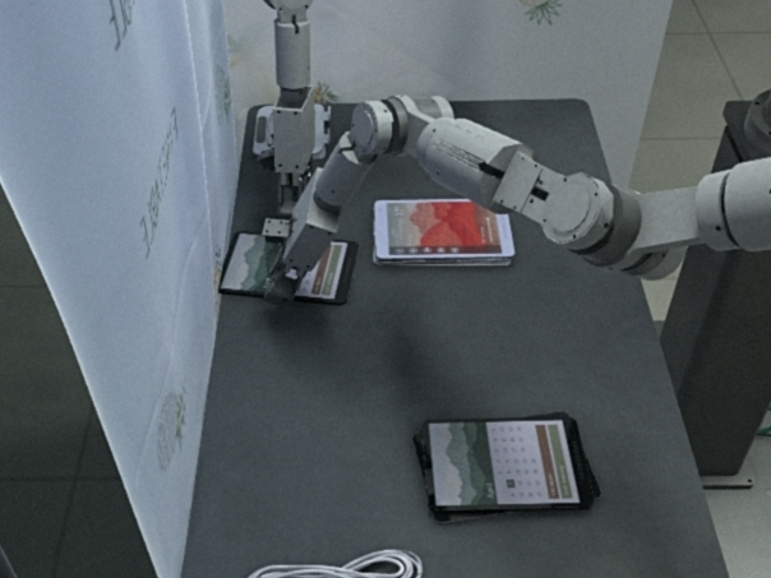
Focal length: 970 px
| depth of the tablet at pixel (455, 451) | 117.3 centimetres |
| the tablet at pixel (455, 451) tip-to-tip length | 19.3 centimetres |
